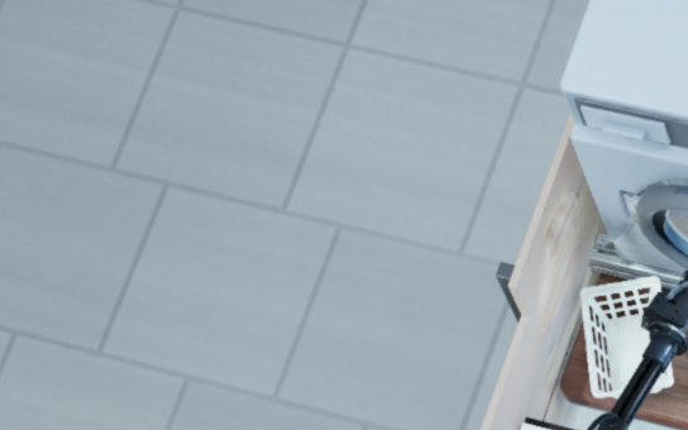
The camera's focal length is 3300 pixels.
Input: How far off is the washing machine soap drawer seen at x=597, y=115 from whoever took this picture in m?
Output: 3.72 m
Input: Distance from the white basket seen at x=617, y=334 to the washing machine soap drawer seen at x=597, y=115 in m?
Output: 0.45 m
Input: Is point x=630, y=151 nearer to the camera than point x=376, y=264, or the other way round?
Output: point x=630, y=151
